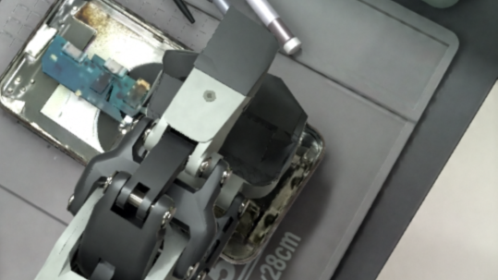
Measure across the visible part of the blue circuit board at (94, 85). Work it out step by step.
Physical size ≈ 2.2 cm
Edges: (85, 100), (110, 59)
Size in pixels = √((110 - 85)² + (100 - 59)²) = 48 px
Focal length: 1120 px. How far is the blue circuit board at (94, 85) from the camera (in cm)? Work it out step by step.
Depth = focal length · physical size / size in pixels = 1120 · 2.2 / 48 = 51.3 cm
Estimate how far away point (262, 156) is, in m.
0.429
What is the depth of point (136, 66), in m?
0.508
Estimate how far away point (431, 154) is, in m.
0.496
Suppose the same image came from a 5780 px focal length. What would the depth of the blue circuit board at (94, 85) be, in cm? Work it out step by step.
Depth = focal length · physical size / size in pixels = 5780 · 2.2 / 48 = 264.9 cm
